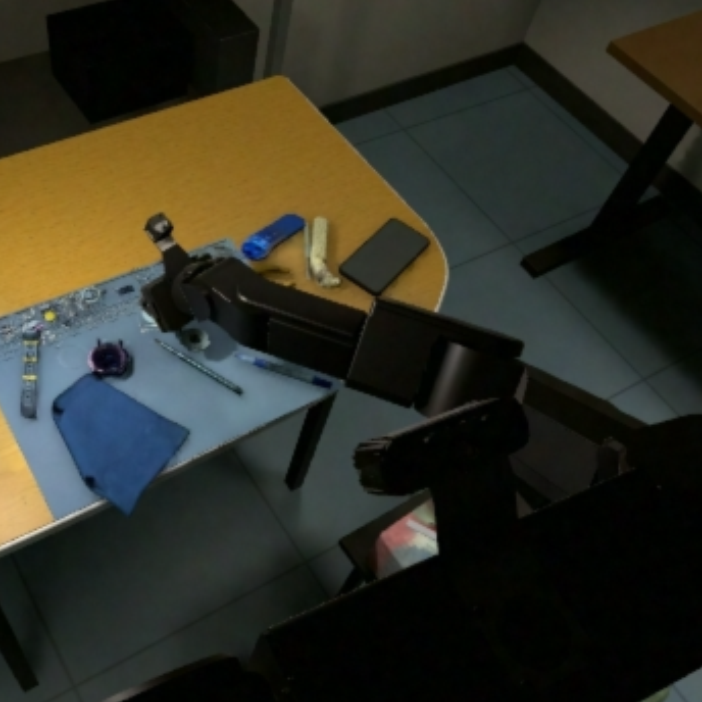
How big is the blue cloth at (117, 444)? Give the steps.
Real size ≈ 17.1 cm
Edges: (53, 400), (159, 473)
Size in pixels = √((159 - 53)² + (473 - 400)²) = 129 px
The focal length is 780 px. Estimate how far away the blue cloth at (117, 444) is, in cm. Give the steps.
Distance from the camera = focal length · real size / size in pixels = 780 · 17.1 / 129 = 103.4 cm
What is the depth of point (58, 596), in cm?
176.7
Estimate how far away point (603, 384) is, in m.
2.260
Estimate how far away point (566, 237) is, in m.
2.511
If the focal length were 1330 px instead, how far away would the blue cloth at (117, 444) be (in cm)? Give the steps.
Distance from the camera = focal length · real size / size in pixels = 1330 · 17.1 / 129 = 176.3 cm
